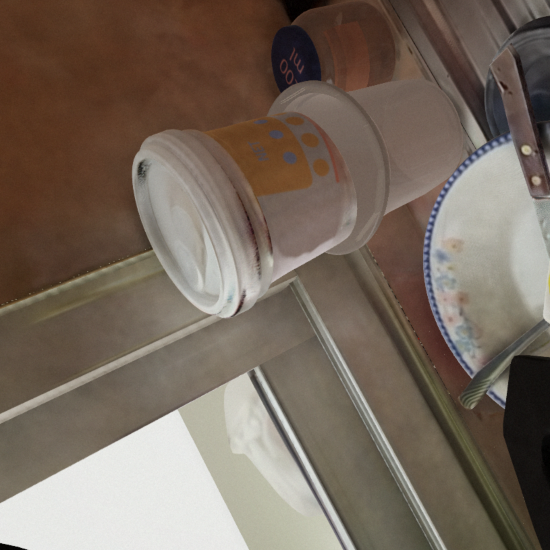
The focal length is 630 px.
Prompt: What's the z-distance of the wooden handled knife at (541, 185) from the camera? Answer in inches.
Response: Its depth is about 15.4 inches.

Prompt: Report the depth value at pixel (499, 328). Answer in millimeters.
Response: Roughly 485 millimeters from the viewpoint.

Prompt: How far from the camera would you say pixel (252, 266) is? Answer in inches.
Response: The depth is 14.4 inches.

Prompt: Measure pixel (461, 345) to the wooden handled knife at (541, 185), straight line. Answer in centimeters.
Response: Just about 15.1 centimeters.

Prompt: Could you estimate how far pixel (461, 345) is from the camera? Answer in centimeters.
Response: About 49.0 centimeters.

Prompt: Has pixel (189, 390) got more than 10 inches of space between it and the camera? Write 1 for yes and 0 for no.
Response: 1

